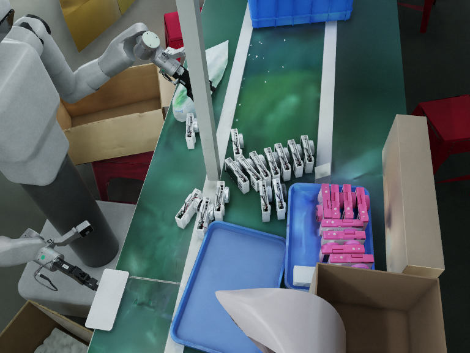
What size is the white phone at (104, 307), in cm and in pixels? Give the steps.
True size ≈ 16.8 cm
Opposite edges: (97, 329), (117, 270)
Size in pixels = √((117 − 97)² + (329 − 270)²) = 62 px
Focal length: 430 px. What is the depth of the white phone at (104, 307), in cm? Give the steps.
Depth = focal length × true size ÷ size in pixels = 430 × 16.8 ÷ 62 = 116.5 cm
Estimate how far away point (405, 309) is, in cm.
113.8
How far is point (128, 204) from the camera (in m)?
1.948
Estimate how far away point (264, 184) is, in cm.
137.2
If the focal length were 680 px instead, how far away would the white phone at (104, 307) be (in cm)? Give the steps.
Depth = focal length × true size ÷ size in pixels = 680 × 16.8 ÷ 62 = 184.3 cm
